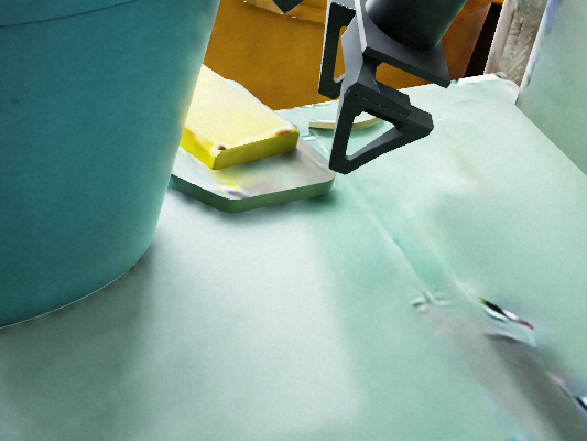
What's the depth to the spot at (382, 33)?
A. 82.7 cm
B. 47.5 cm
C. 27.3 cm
A
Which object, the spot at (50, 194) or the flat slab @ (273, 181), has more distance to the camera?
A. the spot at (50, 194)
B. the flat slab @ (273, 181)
B
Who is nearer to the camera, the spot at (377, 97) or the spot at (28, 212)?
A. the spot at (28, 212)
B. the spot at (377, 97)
A
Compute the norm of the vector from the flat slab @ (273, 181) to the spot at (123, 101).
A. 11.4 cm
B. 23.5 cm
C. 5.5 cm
B
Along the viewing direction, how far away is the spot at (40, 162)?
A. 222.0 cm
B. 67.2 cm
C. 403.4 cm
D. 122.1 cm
B
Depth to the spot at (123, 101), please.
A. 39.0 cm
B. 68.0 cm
B
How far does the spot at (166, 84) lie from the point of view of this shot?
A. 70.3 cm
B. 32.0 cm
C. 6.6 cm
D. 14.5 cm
A
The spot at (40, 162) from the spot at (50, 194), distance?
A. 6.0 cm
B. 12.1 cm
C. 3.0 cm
C
